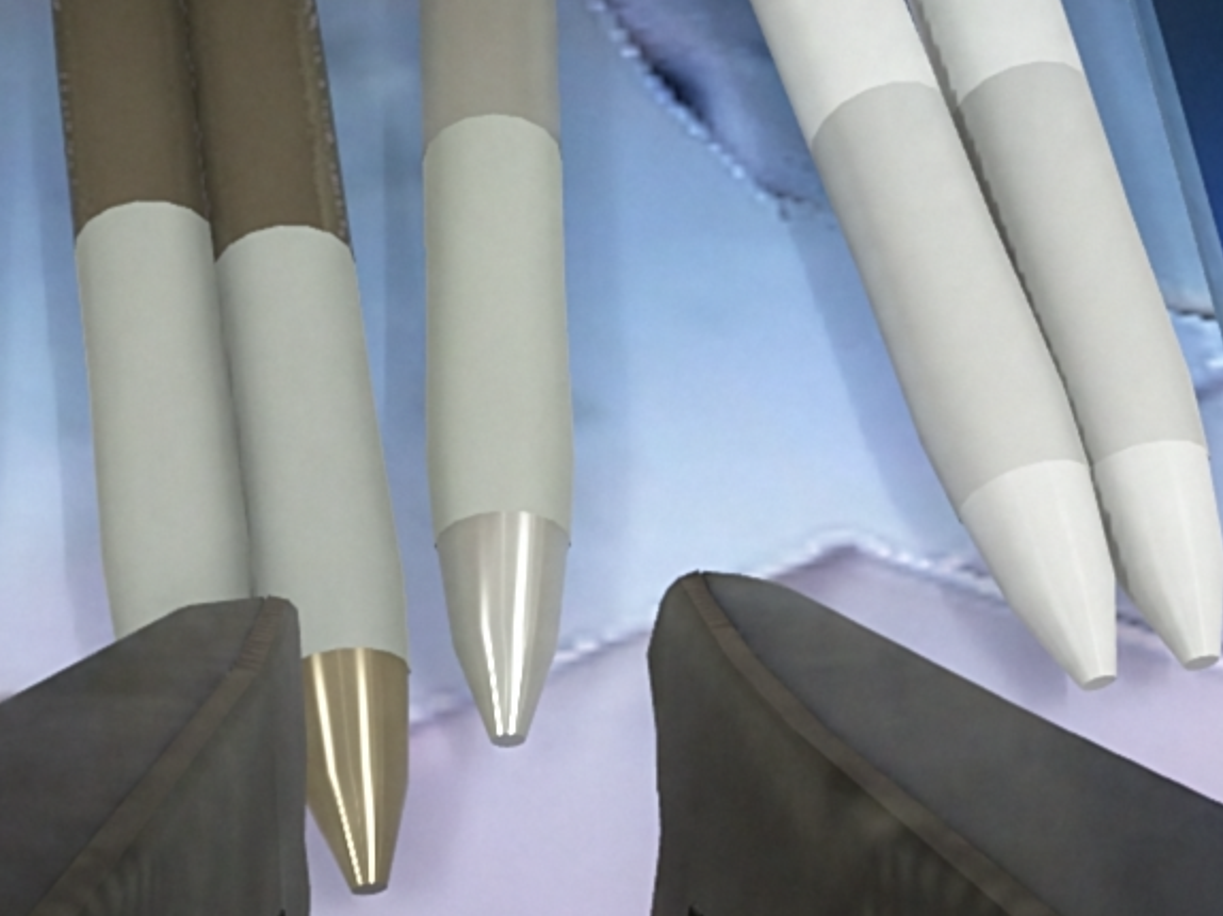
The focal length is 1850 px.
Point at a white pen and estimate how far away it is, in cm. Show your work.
Pixel: (1023, 486)
Opposite edges: (852, 256), (986, 204)
Apparent size = sqrt((986 - 852)^2 + (256 - 204)^2) = 144 px
Real size ≈ 1.0 cm
Depth = focal length * real size / apparent size = 1850 * 1.0 / 144 = 12.8 cm
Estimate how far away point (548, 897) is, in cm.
12.3
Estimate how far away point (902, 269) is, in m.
0.137
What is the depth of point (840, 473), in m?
0.138
